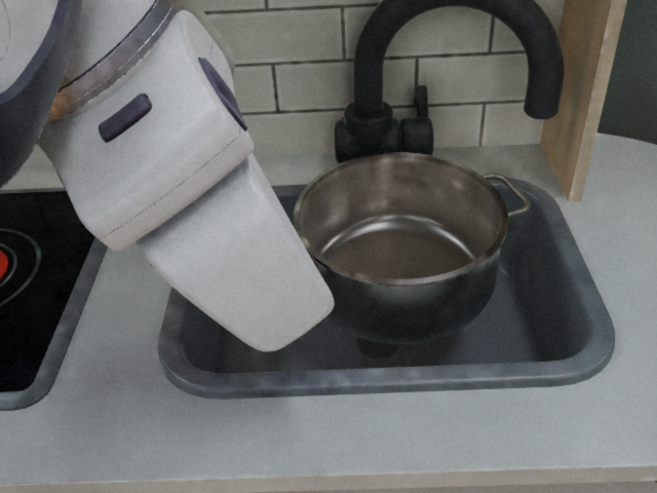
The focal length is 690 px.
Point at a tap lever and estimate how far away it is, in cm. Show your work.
Pixel: (411, 143)
Edges: (400, 121), (431, 119)
Size in pixels = sqrt((431 - 400)**2 + (121 - 119)**2) = 31 px
True size ~ 2.1 cm
Distance = focal length * true size / size in pixels = 690 * 2.1 / 31 = 46.7 cm
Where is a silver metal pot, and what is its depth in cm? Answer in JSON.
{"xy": [381, 241], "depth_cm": 45.3}
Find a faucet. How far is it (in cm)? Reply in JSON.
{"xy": [540, 70], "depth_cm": 40.9}
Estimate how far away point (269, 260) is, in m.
0.252
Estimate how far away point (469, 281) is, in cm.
36.0
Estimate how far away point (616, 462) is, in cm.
30.5
